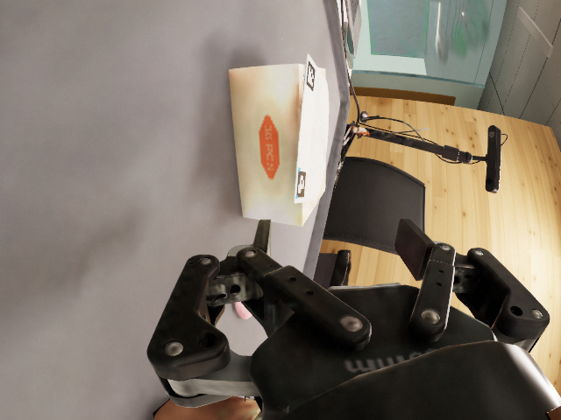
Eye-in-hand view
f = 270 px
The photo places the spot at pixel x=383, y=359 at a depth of 6.4 centimetres.
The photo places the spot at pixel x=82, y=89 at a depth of 9.2 centimetres.
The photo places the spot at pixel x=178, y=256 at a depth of 17.6 centimetres.
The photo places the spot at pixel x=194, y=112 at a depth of 17.0 centimetres.
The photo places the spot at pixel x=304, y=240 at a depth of 49.3 centimetres.
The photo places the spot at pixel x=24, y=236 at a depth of 7.6 centimetres.
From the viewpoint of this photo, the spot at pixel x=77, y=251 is 10.3 centimetres away.
